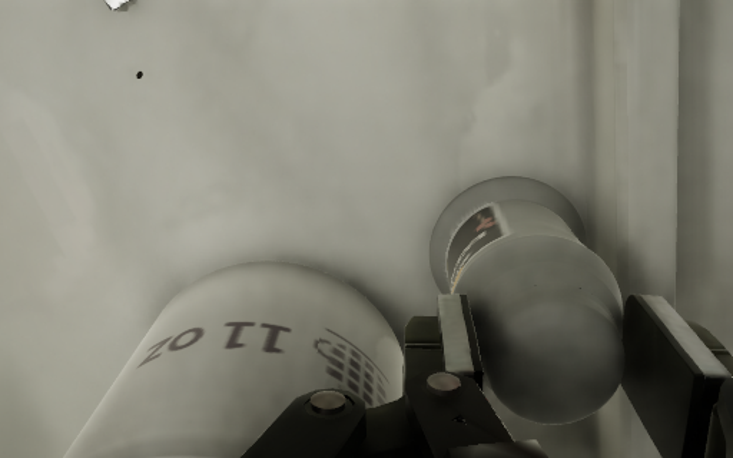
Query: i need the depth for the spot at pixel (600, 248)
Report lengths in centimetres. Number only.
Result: 20.7
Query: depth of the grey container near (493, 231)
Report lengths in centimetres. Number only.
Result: 18.4
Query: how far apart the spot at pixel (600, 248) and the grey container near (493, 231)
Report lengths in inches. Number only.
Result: 1.6
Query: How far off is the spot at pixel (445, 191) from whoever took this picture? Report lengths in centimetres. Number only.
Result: 21.2
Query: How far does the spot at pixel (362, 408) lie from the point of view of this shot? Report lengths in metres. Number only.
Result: 0.116
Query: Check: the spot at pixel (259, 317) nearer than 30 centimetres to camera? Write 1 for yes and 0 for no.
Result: 1
